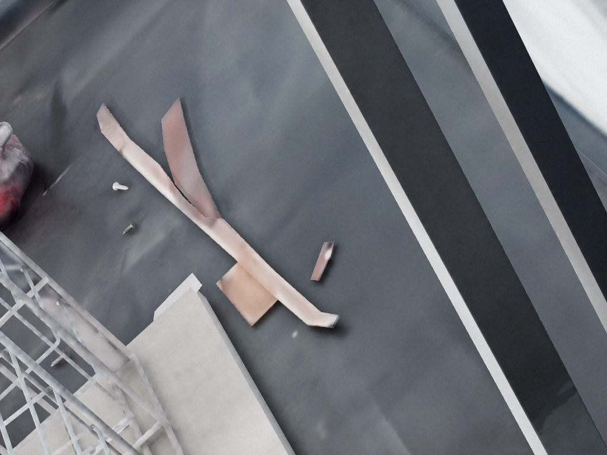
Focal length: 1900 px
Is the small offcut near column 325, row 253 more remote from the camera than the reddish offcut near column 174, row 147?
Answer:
nope
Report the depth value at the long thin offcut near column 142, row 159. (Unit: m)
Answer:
1.76 m
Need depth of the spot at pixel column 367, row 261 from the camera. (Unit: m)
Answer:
1.41 m
